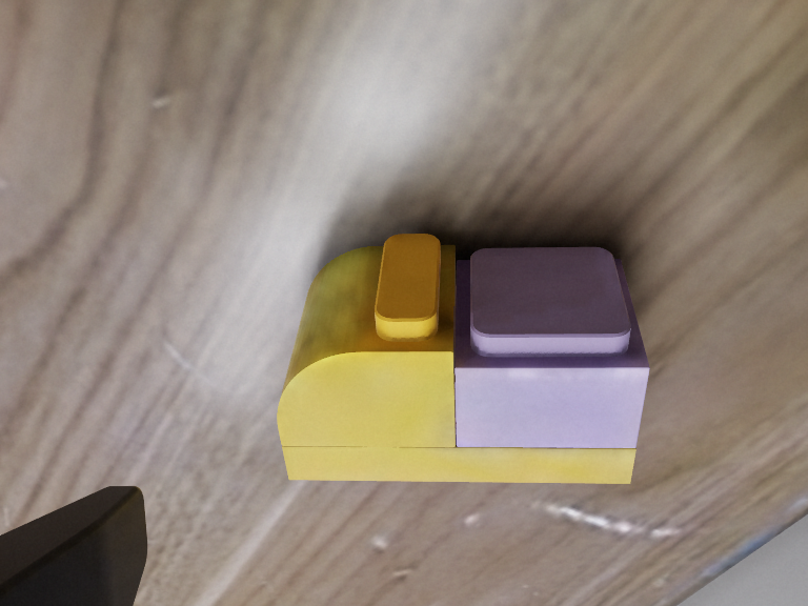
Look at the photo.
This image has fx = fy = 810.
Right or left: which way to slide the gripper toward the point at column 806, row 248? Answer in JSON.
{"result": "right"}
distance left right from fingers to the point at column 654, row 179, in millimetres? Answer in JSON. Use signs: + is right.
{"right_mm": 36}
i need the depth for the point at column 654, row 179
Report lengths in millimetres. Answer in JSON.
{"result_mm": 147}
